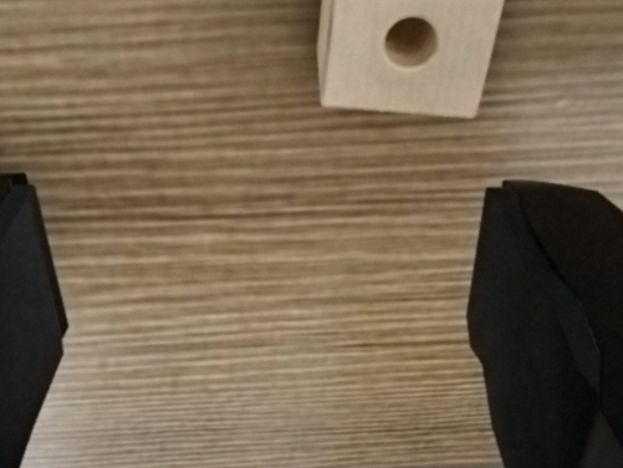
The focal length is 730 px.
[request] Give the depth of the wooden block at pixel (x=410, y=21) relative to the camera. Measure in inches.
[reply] about 6.0 inches
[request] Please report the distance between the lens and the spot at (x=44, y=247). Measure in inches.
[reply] about 3.3 inches
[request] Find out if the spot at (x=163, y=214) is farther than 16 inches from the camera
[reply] no
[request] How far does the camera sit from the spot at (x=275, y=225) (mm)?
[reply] about 191 millimeters
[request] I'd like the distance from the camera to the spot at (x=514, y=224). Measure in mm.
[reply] about 75 millimeters
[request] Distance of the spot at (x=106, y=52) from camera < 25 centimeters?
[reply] yes
